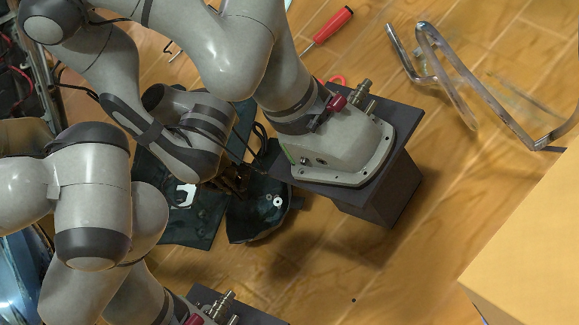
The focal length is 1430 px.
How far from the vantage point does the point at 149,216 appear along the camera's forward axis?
2.090 metres

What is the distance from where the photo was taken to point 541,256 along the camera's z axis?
174.1 centimetres

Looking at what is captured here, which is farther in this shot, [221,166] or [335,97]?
[221,166]

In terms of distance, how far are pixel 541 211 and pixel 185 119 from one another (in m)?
1.018

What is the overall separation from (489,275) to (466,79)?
0.849 m

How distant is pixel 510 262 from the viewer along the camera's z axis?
1.754 metres

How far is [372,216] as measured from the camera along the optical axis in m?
2.789

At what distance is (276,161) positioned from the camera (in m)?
2.766

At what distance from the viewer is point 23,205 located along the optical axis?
1.979 metres

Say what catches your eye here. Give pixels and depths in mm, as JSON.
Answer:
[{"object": "bent metal bar", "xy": [458, 102], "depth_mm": 2603}, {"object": "red handled screwdriver", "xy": [339, 18], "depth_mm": 3164}]

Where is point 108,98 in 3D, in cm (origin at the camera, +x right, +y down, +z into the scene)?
(-32.4, -11.5, 256.0)

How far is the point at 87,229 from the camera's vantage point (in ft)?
6.482

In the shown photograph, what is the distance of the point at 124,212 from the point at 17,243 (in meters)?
0.676

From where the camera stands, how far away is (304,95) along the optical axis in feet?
8.436

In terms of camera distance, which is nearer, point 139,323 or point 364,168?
point 139,323

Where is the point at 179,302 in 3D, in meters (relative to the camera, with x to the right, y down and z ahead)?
(-0.192, 0.243, 2.490)

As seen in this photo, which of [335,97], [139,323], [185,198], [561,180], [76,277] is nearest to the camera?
[561,180]

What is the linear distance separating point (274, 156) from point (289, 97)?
0.497 metres
